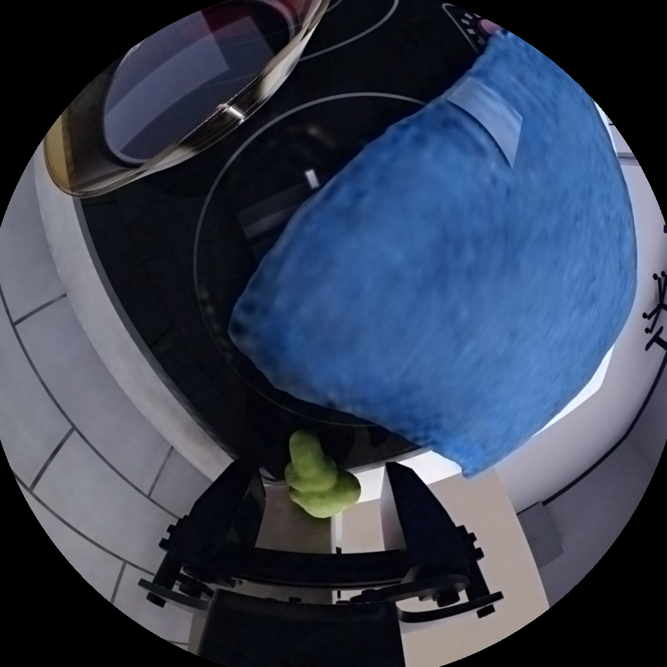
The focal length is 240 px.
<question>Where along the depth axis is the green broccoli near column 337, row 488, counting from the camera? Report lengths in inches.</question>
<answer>3.0 inches</answer>
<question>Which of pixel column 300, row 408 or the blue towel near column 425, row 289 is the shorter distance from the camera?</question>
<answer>The blue towel near column 425, row 289</answer>
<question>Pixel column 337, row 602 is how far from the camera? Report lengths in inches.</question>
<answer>1.3 inches</answer>
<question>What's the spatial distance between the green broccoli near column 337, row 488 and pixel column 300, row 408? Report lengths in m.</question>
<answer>0.034 metres</answer>
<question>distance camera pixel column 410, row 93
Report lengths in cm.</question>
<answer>3.8 centimetres</answer>
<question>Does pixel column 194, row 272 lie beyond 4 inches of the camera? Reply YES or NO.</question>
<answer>NO</answer>
